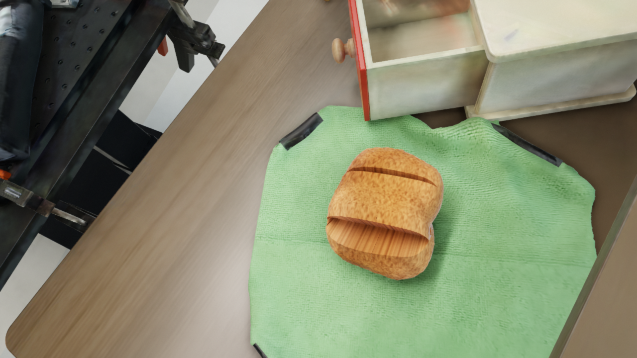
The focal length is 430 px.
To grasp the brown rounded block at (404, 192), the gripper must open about 0.09m.
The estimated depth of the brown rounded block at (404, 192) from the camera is 0.33m.
